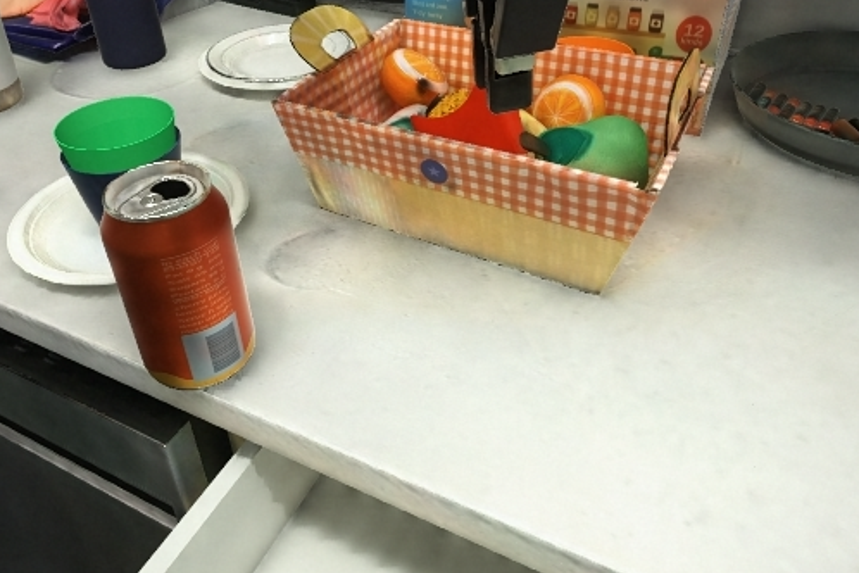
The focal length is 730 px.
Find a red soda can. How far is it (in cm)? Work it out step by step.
Position in the image: (197, 335)
Opposite edges: (145, 164), (218, 384)
Apparent span = √((218 − 145)² + (384 − 164)²) = 232 px
True span ≈ 12.9 cm
Distance from the camera = focal length × true span / apparent span = 730 × 12.9 / 232 = 40.6 cm
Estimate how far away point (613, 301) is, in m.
0.459
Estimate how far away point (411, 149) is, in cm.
46.0
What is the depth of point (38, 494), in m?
0.654
